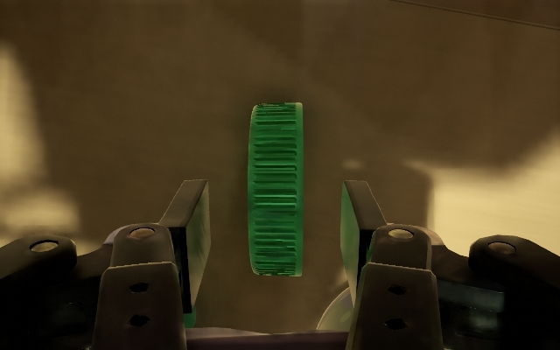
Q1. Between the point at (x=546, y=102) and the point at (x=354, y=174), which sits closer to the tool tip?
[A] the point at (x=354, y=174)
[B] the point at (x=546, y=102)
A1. [A]

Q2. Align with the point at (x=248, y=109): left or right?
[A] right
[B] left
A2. [B]

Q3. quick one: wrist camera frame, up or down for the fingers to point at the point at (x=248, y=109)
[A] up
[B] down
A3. [A]

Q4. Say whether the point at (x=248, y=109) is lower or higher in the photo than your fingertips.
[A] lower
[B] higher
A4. [B]

